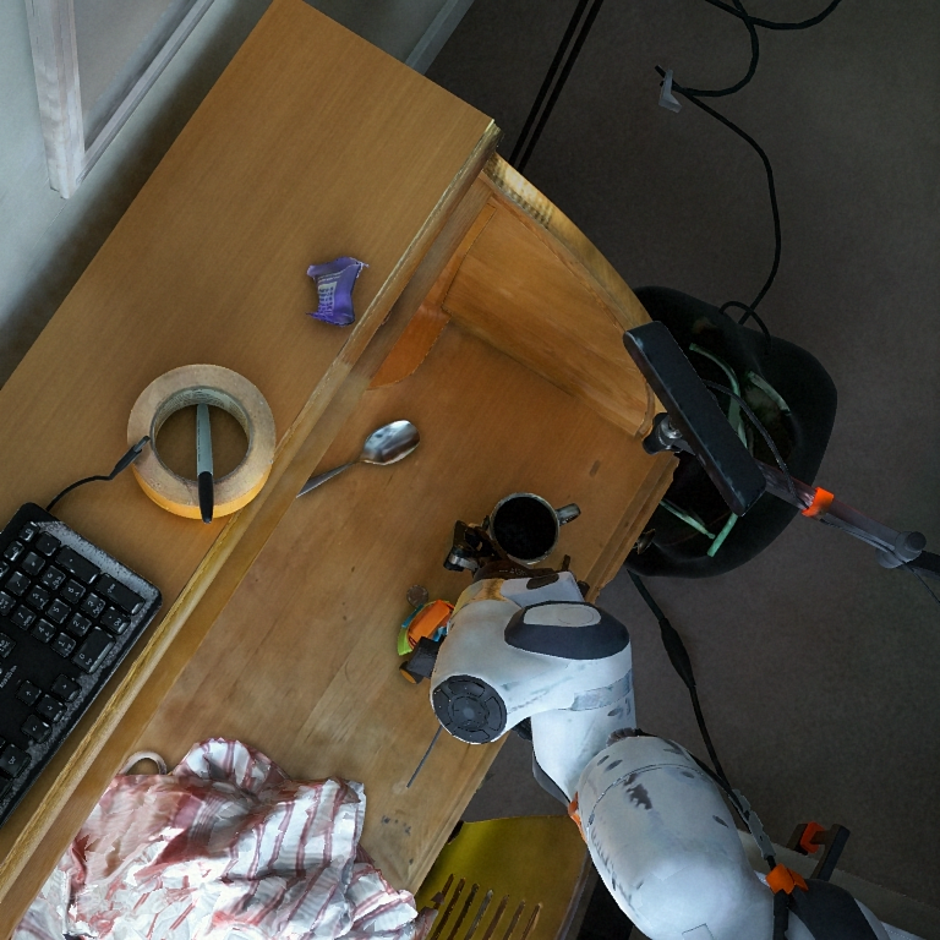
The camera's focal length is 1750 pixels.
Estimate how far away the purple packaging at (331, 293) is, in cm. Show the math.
True size ≈ 5.8 cm
Edge pixels: (324, 321), (341, 257)
Size in the image = sqrt((341 - 324)^2 + (321 - 257)^2) = 66 px
Distance from the camera = focal length * true size / size in the image = 1750 * 5.8 / 66 = 153.8 cm
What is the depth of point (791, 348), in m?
2.528
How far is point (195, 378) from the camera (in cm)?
140.4
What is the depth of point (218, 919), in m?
1.720
